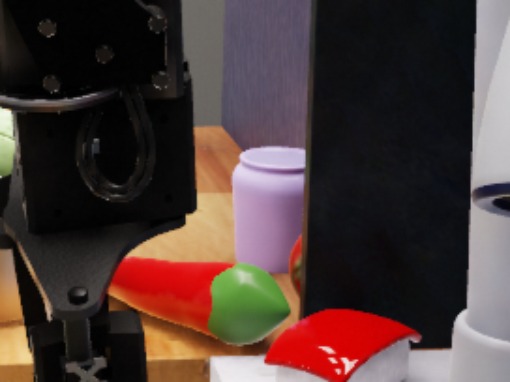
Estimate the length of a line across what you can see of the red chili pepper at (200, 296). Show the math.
Actual size ~ 2.9 cm
Endpoints: (189, 327), (214, 262)
Size in the image = sqrt((214 - 189)**2 + (327 - 262)**2) = 70 px
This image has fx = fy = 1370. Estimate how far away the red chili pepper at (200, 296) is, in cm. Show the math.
Depth = focal length * actual size / size in the image = 1370 * 2.9 / 70 = 56.8 cm
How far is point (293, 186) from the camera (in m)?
0.645
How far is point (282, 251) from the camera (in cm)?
65.2
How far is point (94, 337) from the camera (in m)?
0.349
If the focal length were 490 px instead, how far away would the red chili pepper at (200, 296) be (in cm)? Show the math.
Depth = focal length * actual size / size in the image = 490 * 2.9 / 70 = 20.3 cm
